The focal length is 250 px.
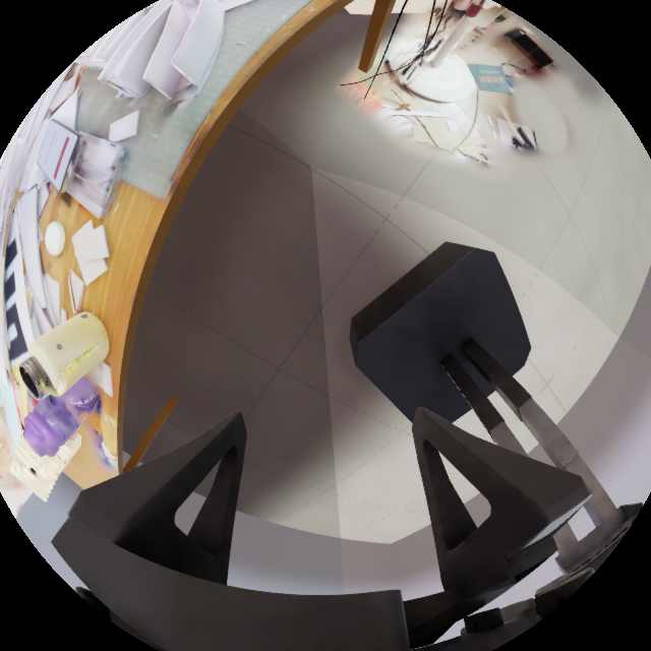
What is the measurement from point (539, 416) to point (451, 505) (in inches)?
23.13

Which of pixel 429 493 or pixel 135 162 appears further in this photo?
pixel 135 162

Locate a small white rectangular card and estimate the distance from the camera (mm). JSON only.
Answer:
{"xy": [131, 126], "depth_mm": 155}

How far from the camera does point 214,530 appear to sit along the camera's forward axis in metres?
0.065

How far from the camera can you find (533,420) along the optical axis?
420 millimetres

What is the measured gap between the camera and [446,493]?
2.91 inches

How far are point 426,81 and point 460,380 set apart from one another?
1.123 metres

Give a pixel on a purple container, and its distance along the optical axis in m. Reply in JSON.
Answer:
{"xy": [58, 412], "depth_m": 0.208}

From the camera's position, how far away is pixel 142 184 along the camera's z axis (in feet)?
0.619

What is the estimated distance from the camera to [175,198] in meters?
0.209

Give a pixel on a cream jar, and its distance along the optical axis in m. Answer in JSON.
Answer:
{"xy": [70, 344], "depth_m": 0.188}

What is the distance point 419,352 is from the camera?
80.6 centimetres

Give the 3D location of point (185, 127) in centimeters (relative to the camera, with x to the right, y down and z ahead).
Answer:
(-14.0, -19.8, 16.9)

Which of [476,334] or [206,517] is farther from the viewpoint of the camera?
[476,334]

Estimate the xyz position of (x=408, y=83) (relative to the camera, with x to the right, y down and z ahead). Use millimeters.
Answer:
(321, -935, 616)

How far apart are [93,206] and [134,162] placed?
80 millimetres

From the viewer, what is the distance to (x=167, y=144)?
0.174 m

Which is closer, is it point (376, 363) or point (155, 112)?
point (155, 112)

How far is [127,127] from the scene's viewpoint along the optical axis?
0.507 feet

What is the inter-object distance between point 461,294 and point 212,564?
846mm

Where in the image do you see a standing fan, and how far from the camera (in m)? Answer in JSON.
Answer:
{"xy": [436, 78], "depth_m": 0.576}

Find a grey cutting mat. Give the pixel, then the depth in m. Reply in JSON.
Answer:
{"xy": [170, 148], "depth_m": 0.176}
